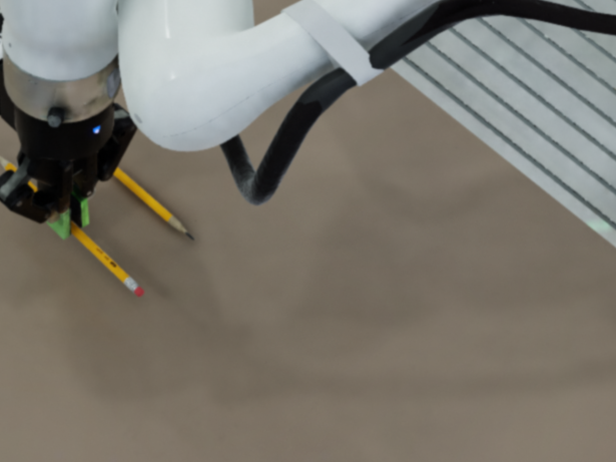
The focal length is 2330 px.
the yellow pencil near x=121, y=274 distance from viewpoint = 1.8 metres
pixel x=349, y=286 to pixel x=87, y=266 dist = 0.2 metres
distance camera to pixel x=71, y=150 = 1.7 metres
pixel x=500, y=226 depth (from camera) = 1.9 metres
